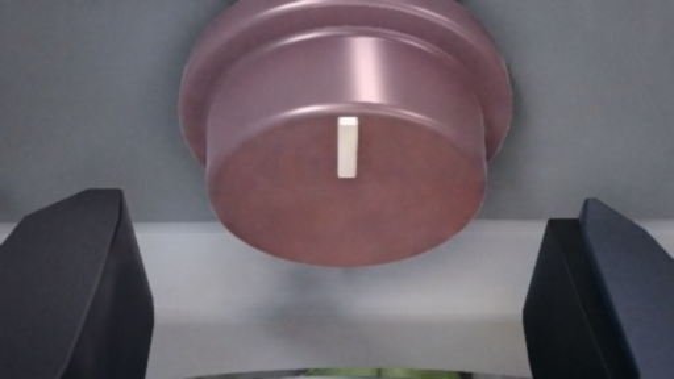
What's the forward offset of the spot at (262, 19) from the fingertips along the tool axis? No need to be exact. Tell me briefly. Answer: Looks like 1 cm.
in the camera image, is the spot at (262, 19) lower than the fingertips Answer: No.
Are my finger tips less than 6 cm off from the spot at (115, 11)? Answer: Yes.
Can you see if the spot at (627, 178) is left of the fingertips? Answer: No.
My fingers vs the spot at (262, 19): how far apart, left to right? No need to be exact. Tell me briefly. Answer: My estimate is 1 cm to the left.
